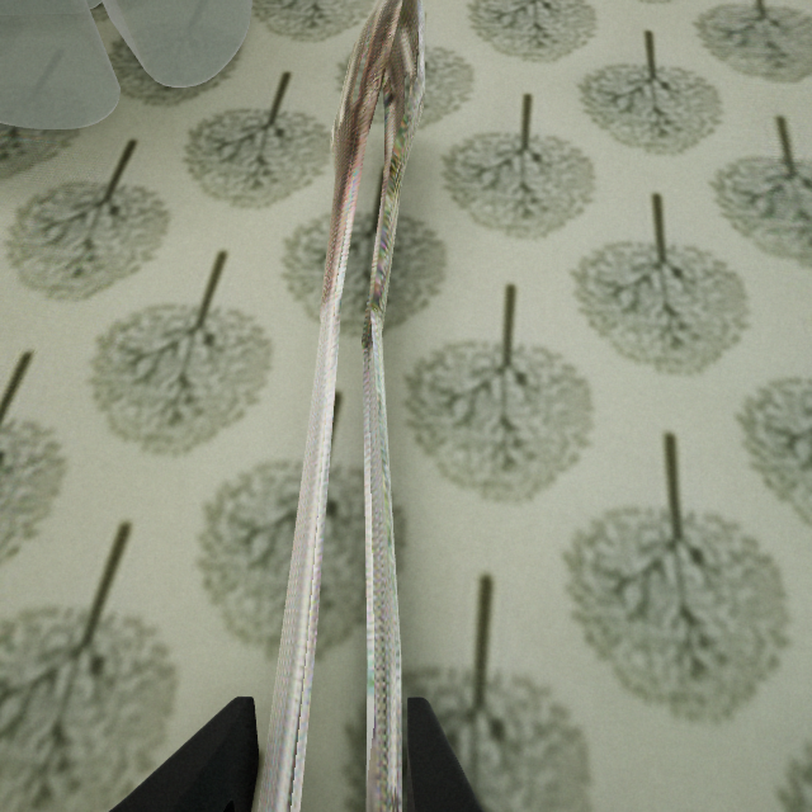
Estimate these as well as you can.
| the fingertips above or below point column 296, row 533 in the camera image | below |
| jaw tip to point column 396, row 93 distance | 6.6 inches |
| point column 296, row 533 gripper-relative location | left by 0.3 inches, up by 1.0 inches, forward by 0.8 inches |
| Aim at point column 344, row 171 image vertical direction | up |
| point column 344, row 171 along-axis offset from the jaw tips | 3.0 inches |
